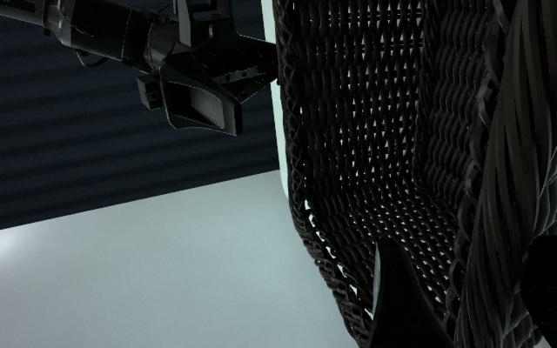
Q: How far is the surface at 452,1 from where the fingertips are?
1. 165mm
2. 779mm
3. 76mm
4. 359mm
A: 1.
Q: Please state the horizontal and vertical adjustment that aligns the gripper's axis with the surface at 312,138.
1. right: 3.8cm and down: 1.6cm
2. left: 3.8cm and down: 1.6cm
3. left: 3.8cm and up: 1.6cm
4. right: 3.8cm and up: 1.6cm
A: 2.
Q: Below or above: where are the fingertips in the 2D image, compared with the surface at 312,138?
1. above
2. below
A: 2.
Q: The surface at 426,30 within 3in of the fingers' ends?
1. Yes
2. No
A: 2.
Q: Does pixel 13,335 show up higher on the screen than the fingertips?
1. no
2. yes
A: 1.
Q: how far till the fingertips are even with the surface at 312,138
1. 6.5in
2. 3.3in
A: 1.
